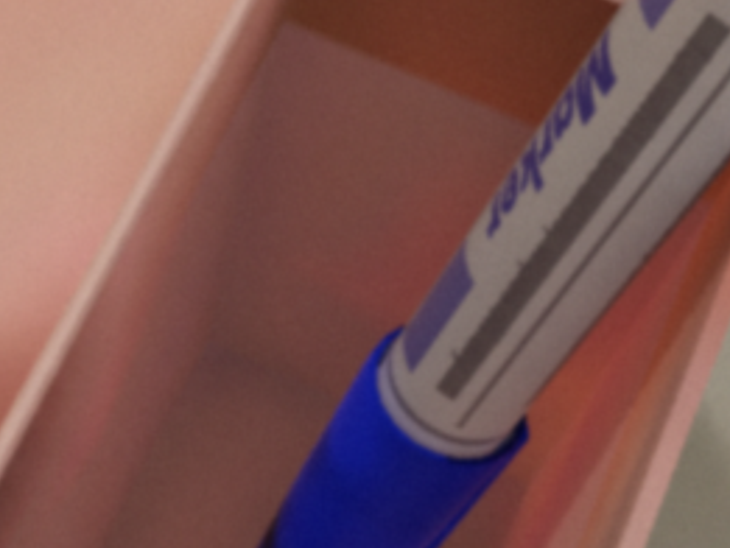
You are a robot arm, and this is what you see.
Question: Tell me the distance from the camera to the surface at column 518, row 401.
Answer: Around 19.5 centimetres

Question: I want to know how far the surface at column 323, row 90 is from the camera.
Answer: Around 20.1 centimetres

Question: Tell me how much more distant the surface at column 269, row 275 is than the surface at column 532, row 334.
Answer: Around 4.9 centimetres

